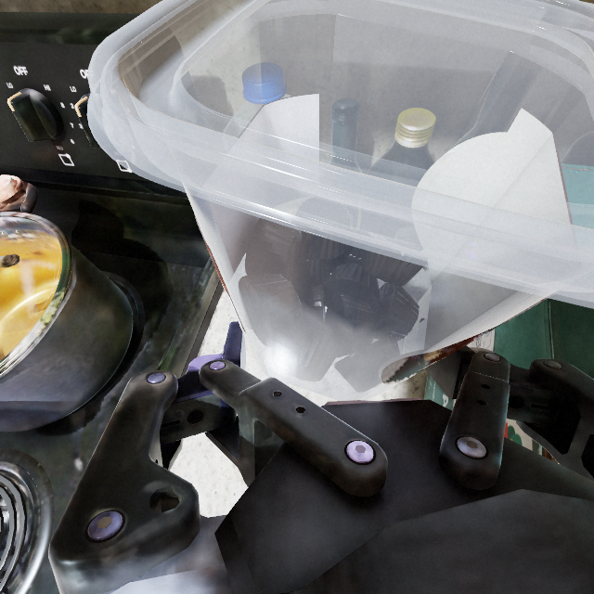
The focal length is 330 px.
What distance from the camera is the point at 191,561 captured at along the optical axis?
63mm

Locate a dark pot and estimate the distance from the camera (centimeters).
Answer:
(45, 393), 33.9 centimeters

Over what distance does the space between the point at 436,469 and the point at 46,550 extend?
1.486 feet

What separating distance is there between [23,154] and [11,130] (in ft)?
0.095

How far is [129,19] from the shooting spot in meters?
0.308

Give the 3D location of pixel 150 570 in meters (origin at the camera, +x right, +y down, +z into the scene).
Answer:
(-0.027, 0.050, 0.061)

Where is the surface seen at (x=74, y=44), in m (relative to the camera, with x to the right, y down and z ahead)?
(-0.203, -0.231, 0.306)

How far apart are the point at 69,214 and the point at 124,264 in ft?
0.494

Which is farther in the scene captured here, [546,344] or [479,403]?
[546,344]

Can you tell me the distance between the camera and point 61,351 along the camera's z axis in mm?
331

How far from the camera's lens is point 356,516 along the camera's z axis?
6.5 centimetres

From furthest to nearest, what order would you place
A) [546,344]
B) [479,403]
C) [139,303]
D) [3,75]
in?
[139,303] → [3,75] → [546,344] → [479,403]

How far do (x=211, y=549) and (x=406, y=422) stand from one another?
55 mm

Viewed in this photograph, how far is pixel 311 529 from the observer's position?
0.062m

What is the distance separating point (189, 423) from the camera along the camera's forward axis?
0.108m

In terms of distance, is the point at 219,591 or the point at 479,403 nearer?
the point at 219,591

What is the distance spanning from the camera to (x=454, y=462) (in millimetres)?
71

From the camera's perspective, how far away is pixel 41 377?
324 millimetres
